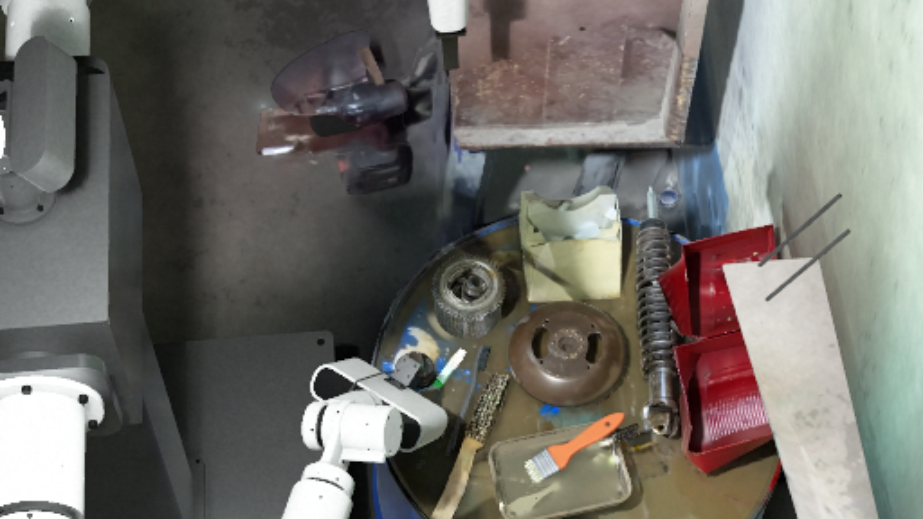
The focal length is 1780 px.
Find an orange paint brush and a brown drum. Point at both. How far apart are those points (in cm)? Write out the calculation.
Orange paint brush: pixel (543, 464), depth ≈ 235.7 cm
Brown drum: pixel (541, 382), depth ≈ 240.9 cm
Gap in the image plane ≈ 10.4 cm
Depth gap = 240.9 - 235.7 = 5.2 cm
Total distance = √(gap in the image plane² + depth gap²) = √(10.4² + 5.2²) = 11.6 cm
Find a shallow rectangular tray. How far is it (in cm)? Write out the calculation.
Position in the image: (590, 469)
Edge pixels: (495, 487), (623, 459)
Span in pixels = √((623 - 495)² + (487 - 459)²) = 131 px
Actual span ≈ 17.2 cm
Distance = focal length × actual span / span in pixels = 1780 × 17.2 / 131 = 233.7 cm
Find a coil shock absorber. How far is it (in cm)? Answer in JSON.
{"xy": [660, 408], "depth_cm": 237.8}
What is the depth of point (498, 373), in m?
2.450
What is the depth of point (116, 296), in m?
1.809
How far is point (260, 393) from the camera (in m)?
2.637
